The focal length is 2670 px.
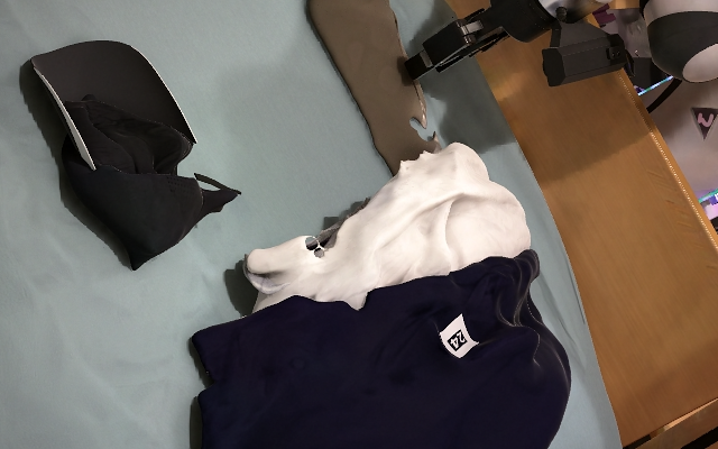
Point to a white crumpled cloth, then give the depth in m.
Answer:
(397,240), 2.458 m

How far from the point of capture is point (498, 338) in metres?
2.469

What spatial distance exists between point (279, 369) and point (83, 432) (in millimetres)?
221

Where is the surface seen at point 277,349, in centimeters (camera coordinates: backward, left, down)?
(-237.6, 7.2, 11.1)

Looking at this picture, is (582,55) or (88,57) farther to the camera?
(582,55)

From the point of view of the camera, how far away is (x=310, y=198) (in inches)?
102.87

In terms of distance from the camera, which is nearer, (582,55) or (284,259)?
(284,259)

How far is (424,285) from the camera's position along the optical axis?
244.9 cm

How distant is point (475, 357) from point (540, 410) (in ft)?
0.369

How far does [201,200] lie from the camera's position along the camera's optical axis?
2.394 metres

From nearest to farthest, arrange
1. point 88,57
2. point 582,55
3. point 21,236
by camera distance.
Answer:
point 21,236, point 88,57, point 582,55

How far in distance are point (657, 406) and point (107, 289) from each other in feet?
2.567

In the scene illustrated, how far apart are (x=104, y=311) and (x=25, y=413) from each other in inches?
6.72

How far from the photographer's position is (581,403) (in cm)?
277.8

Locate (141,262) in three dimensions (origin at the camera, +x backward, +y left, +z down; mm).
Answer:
(-2357, 192, 33)

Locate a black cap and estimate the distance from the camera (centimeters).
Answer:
(113, 141), 237.1 centimeters

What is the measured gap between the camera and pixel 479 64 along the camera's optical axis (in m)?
2.910

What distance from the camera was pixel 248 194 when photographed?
8.299ft

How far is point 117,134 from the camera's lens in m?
2.388
